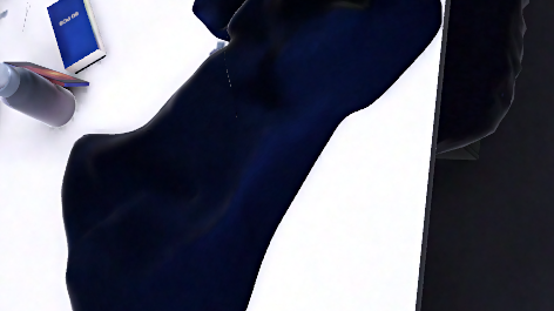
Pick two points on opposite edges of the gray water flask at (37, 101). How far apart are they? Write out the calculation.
Real size ≈ 7.6 cm
Edges: (31, 117), (48, 79)
Size in pixels = √((48 − 31)² + (117 − 79)²) = 42 px
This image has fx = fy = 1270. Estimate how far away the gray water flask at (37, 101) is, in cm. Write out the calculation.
Distance from the camera = focal length × real size ÷ size in pixels = 1270 × 7.6 ÷ 42 = 229.8 cm
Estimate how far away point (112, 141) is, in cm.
230.5
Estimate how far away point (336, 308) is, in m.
2.02
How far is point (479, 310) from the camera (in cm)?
267.7
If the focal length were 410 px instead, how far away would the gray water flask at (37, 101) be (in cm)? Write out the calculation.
Distance from the camera = focal length × real size ÷ size in pixels = 410 × 7.6 ÷ 42 = 74.2 cm
